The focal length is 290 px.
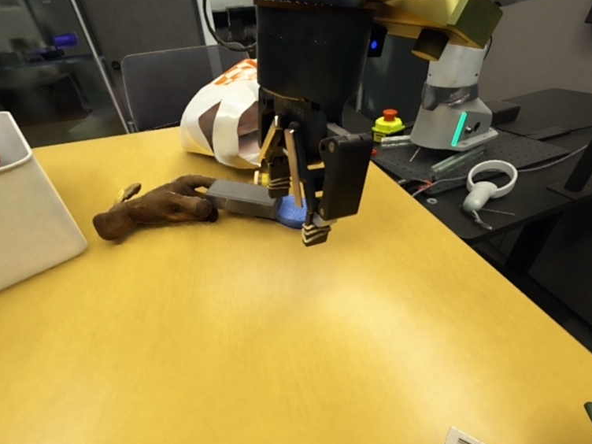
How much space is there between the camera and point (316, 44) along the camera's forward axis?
0.175m

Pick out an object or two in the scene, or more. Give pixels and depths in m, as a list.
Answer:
- controller (479,197): 0.620 m
- dark gray block (239,197): 0.485 m
- white plastic bin (38,238): 0.413 m
- brown plush toy (178,208): 0.510 m

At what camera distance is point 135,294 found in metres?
0.389

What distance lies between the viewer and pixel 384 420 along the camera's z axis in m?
0.251

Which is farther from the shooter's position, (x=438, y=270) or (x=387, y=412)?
(x=438, y=270)

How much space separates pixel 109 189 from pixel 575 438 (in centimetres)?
80.7

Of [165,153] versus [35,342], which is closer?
[35,342]

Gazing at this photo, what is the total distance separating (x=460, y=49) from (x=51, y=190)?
2.664 ft

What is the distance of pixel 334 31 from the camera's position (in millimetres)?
173

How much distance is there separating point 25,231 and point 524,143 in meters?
1.151

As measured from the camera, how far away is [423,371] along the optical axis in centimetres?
28.4

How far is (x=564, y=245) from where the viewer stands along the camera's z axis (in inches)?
55.27

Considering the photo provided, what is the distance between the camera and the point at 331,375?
28.5cm

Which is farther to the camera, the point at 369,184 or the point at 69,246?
the point at 369,184

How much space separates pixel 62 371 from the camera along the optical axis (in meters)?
0.303

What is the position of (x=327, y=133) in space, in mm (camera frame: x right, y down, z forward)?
(22, -59, 202)

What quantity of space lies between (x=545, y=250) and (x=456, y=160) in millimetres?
1166

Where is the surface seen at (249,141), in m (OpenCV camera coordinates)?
(-0.130, -0.219, 0.825)
